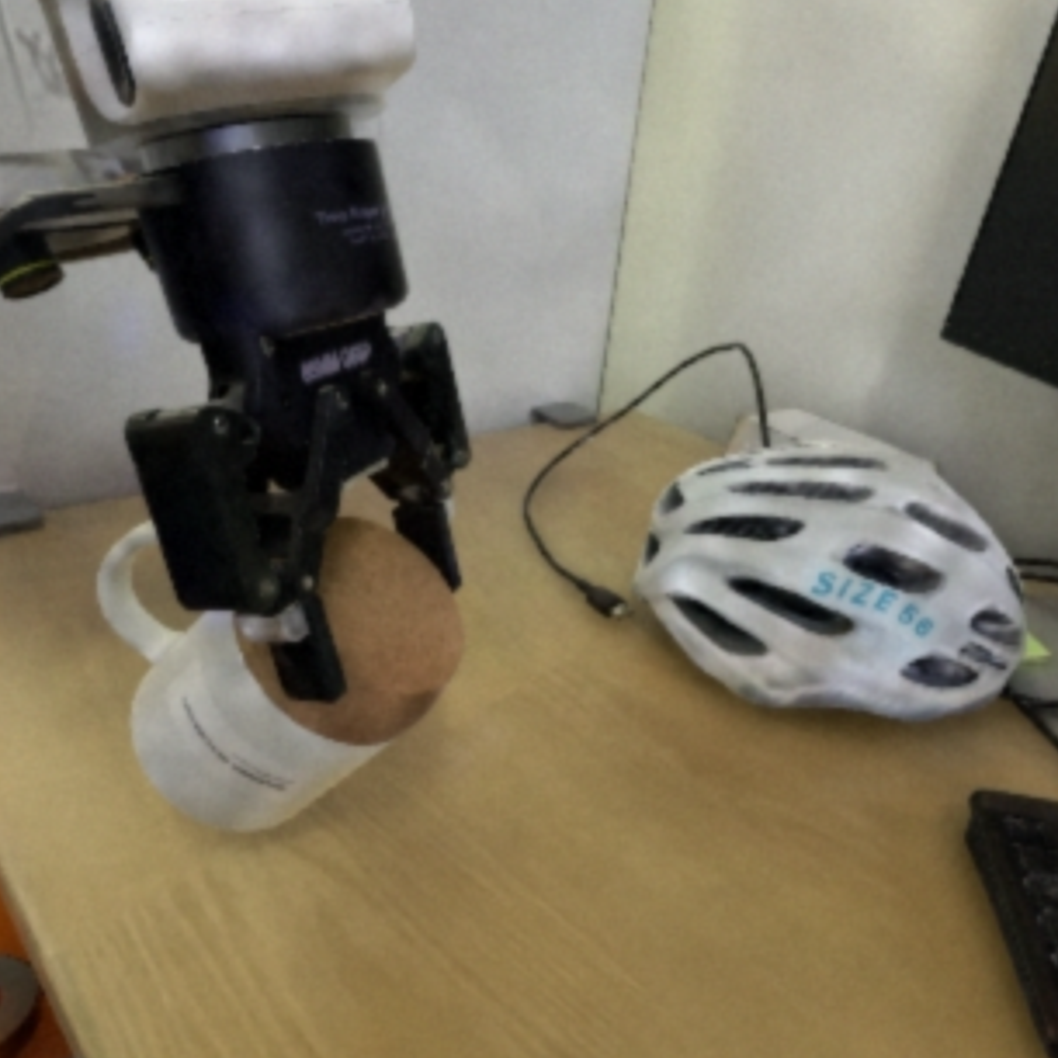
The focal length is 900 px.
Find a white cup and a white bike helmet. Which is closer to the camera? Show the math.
White cup: pixel (192, 730), depth ≈ 33.3 cm
White bike helmet: pixel (848, 577), depth ≈ 49.2 cm
Comparison: 33.3 < 49.2
Closer: white cup
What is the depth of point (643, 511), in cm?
77.6
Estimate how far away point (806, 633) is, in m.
0.499
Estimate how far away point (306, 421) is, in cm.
28.0
